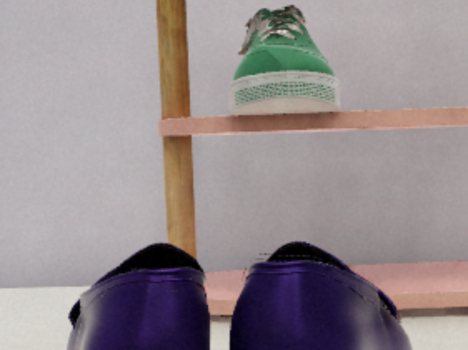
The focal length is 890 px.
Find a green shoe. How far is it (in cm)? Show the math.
Location: (282, 74)
Endpoints: (236, 67), (327, 64)
Size in pixels = sqrt((327 - 236)^2 + (67 - 64)^2) = 91 px
True size ≈ 7.8 cm
Depth = focal length * true size / size in pixels = 890 * 7.8 / 91 = 76.3 cm
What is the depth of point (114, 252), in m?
1.15
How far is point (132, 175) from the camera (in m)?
1.13
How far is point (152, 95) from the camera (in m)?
1.11
